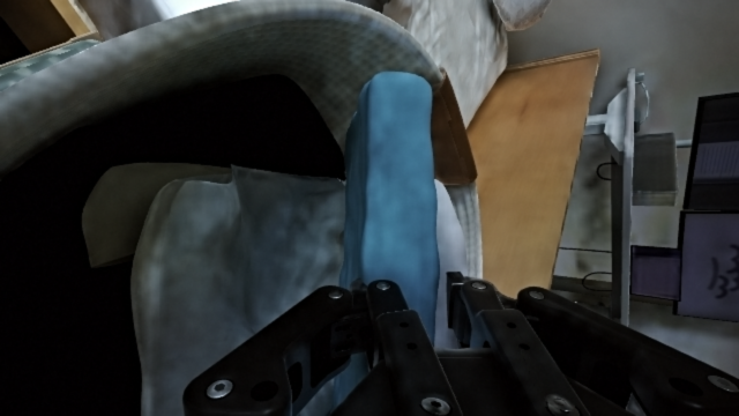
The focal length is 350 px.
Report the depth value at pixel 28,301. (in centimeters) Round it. 13
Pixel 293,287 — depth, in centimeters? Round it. 26
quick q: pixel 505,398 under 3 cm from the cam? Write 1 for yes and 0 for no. 0
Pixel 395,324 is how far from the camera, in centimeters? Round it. 9
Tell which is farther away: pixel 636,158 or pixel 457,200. pixel 636,158
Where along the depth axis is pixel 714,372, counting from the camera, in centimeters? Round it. 9
